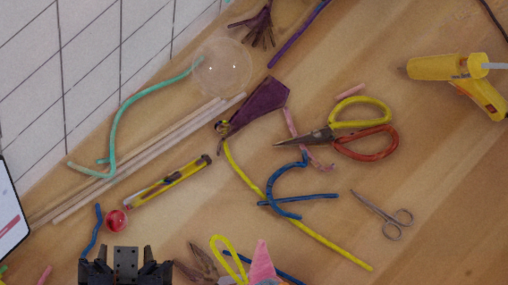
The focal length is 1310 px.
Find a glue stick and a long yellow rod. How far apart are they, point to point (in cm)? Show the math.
Glue stick: pixel (84, 201), depth ≈ 166.0 cm
Long yellow rod: pixel (366, 265), depth ≈ 164.0 cm
Offset across the image ≈ 36.3 cm
Depth offset = 166.0 − 164.0 = 2.0 cm
Total distance = √(offset across the image² + depth offset²) = √(36.3² + 2.0²) = 36.4 cm
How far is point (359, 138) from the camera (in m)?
1.723
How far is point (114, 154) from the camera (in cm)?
169.2
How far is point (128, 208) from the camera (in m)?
1.658
